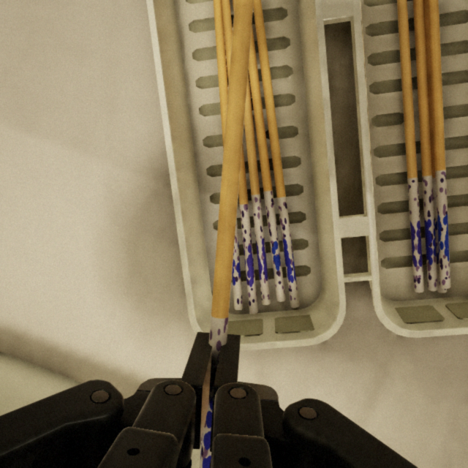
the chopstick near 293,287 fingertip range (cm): 14.2
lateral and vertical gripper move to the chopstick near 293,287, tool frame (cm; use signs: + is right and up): (4.0, -1.7)
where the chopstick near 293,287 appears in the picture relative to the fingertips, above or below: above
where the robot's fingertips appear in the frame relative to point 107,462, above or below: above
